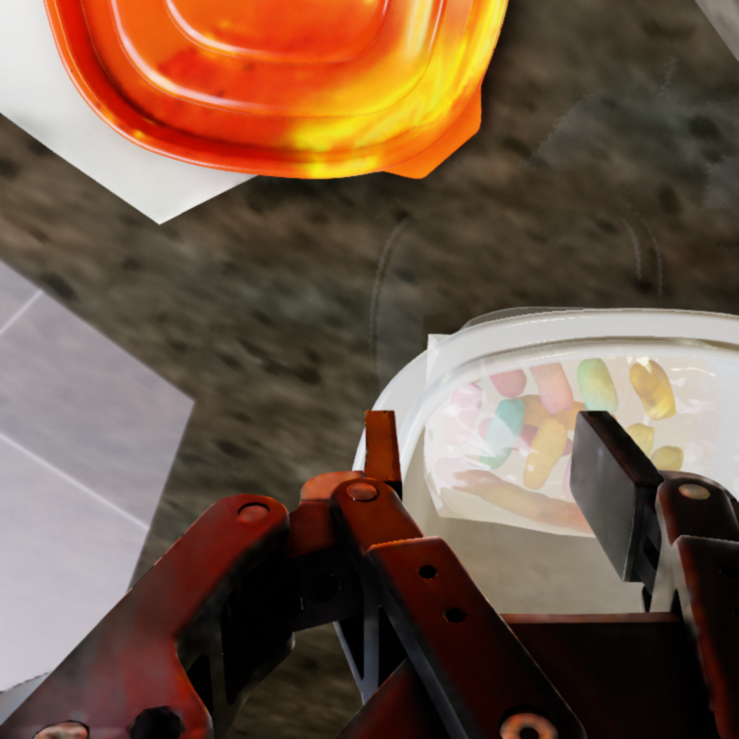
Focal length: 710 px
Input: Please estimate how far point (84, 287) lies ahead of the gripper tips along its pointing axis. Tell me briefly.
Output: 13.1 centimeters in the pointing direction.
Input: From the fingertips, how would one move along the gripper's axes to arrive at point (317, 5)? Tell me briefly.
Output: 4.3 centimeters to the left, 10.9 centimeters up and 10.7 centimeters forward, gripper frame.
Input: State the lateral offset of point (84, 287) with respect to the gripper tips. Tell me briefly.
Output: About 14.1 centimeters to the left, I think.
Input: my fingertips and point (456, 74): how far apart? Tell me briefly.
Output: Close to 14.8 centimeters.
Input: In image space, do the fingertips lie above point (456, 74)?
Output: No.
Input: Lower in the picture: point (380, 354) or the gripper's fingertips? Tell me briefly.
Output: The gripper's fingertips are lower in the picture.
